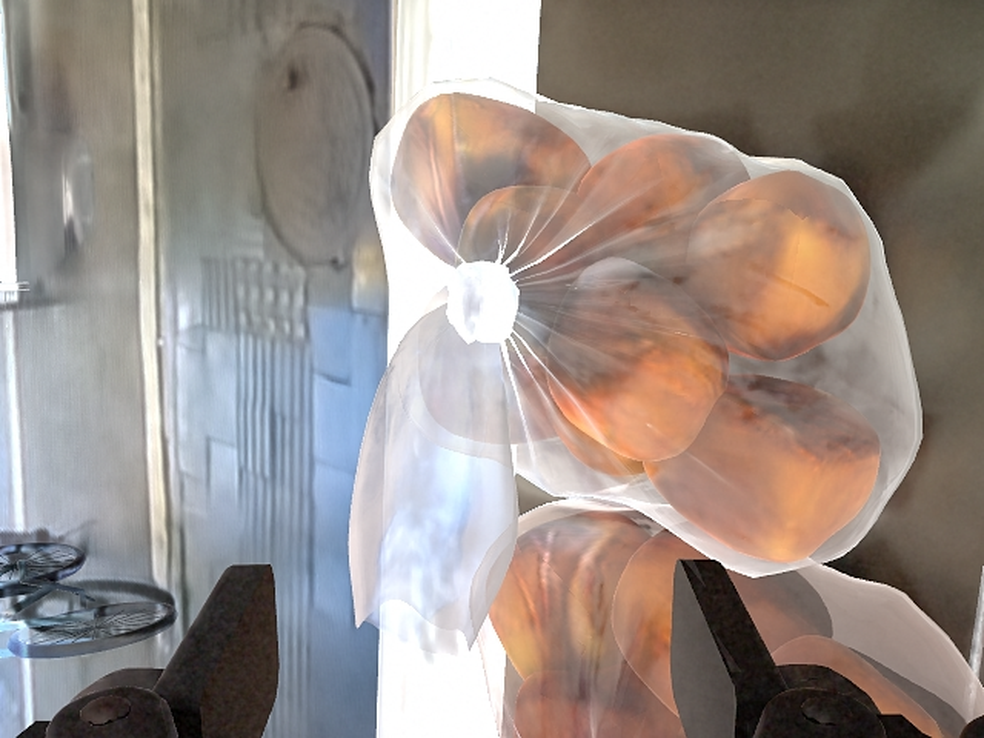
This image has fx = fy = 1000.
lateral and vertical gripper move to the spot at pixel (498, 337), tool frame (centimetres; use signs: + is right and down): (0.4, -2.1)
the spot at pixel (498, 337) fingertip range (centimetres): 10.8
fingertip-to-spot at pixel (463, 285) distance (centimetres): 11.0
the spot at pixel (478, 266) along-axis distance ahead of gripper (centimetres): 10.9
